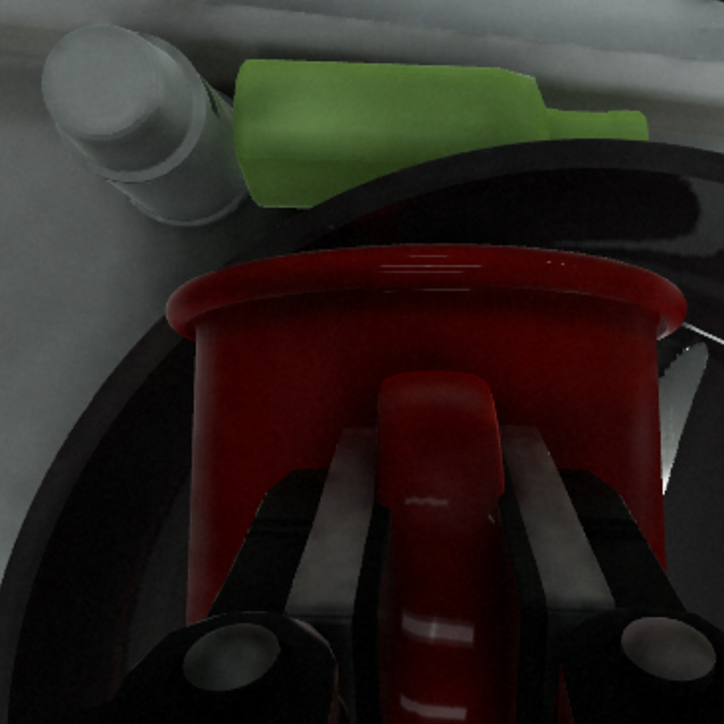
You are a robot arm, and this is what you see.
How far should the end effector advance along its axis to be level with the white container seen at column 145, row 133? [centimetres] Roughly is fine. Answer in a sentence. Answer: The axial distance from the jaws to the white container seen at column 145, row 133 is 10 centimetres.
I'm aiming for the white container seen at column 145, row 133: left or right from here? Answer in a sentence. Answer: The white container seen at column 145, row 133 lies to the gripper's left.
